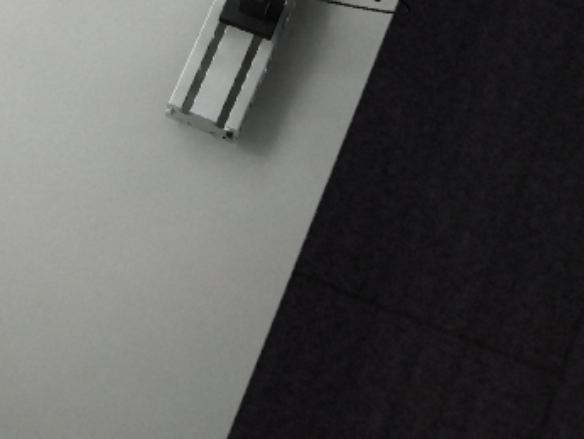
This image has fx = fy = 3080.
lens-to-spot at (524,9) distance: 13.7 feet.
lens-to-spot at (333,412) distance: 13.0 feet.
lens-to-spot at (382,284) distance: 13.2 feet.
